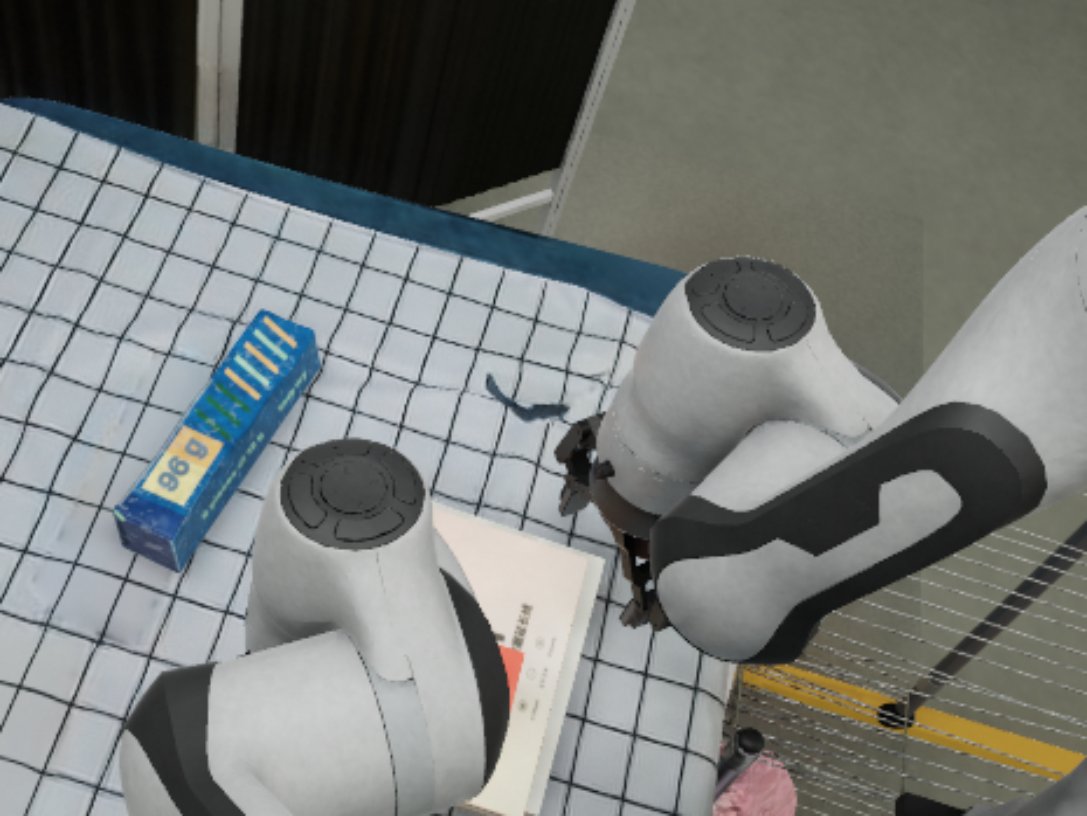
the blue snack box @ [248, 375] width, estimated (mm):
68
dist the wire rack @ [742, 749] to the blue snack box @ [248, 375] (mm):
500
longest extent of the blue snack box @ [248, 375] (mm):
213
